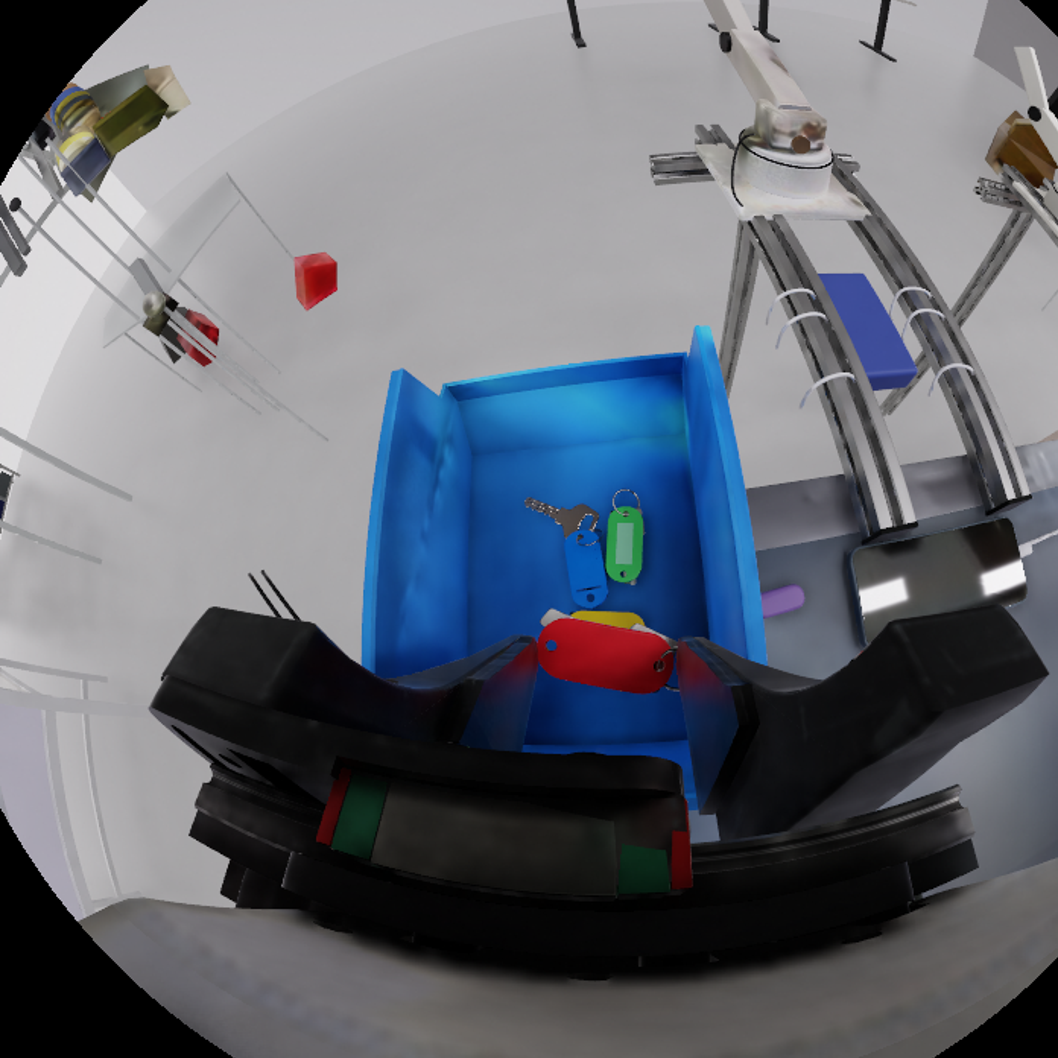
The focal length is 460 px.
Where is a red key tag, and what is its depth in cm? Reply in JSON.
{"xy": [646, 666], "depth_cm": 14.8}
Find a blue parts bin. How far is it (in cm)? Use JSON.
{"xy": [468, 528], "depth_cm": 30.1}
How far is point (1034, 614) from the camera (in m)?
0.215
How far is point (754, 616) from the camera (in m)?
0.157
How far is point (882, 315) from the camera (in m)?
0.296
